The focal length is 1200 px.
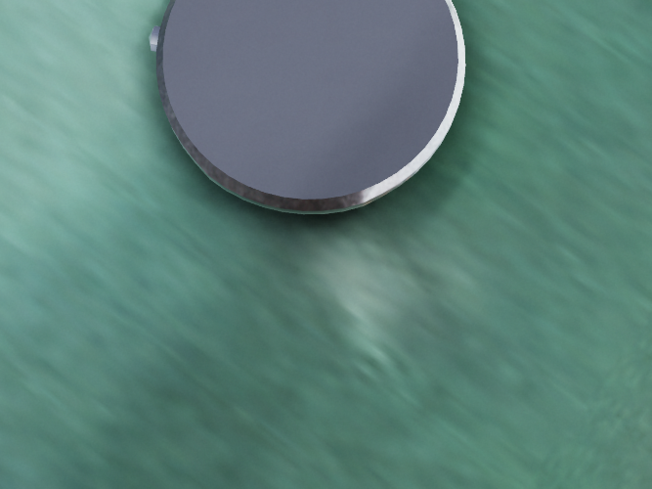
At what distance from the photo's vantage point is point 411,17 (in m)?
0.178

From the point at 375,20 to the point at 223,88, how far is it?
0.025 metres

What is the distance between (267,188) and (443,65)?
0.032 m

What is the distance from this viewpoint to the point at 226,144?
0.174 metres

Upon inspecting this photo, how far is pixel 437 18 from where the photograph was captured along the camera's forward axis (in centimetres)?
17.8

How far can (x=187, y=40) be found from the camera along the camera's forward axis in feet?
0.581

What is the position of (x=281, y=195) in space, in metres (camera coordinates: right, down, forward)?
(-0.006, -0.007, 0.173)

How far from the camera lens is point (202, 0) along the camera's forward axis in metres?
0.178

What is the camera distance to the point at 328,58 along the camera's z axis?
0.579 ft

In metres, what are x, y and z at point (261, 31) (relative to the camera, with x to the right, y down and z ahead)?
(-0.009, -0.031, 0.177)

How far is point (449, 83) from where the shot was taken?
17.6 cm

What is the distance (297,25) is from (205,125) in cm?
2.0

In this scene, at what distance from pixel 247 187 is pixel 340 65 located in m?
0.023

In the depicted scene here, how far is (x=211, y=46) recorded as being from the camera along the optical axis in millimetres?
177

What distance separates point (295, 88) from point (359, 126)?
11 mm

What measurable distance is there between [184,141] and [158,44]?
1.5 centimetres

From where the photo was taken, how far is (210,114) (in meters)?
0.175

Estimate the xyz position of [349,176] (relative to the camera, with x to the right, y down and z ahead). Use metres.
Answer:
(0.003, -0.010, 0.173)
